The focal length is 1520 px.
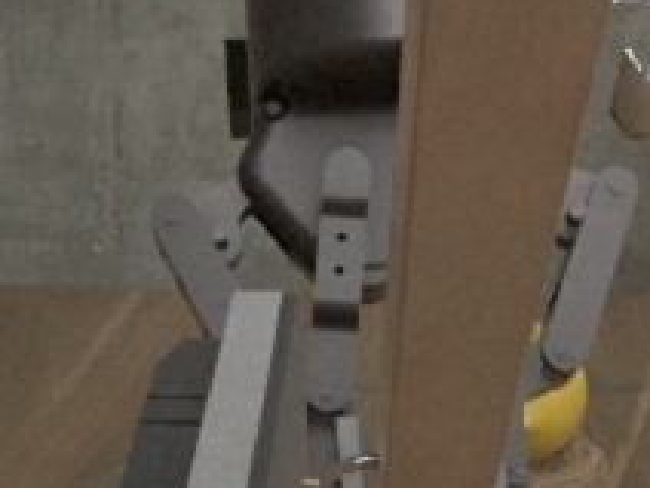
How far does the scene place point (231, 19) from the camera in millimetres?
1223

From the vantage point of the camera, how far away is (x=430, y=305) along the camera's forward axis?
0.27 m

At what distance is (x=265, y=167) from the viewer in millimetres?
409

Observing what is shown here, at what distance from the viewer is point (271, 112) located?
415 mm

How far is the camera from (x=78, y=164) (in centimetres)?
126.8

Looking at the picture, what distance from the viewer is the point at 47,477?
0.92 meters

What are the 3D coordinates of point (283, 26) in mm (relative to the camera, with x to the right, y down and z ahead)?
(-11, -58, 406)

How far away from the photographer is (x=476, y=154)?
0.23 metres

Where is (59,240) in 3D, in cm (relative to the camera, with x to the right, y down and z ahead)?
(-22.1, -0.3, 128.7)

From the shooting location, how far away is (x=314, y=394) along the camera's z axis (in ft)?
1.28

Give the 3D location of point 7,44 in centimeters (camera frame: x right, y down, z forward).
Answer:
(-25.7, -16.2, 124.6)

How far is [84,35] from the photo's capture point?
4.063 ft
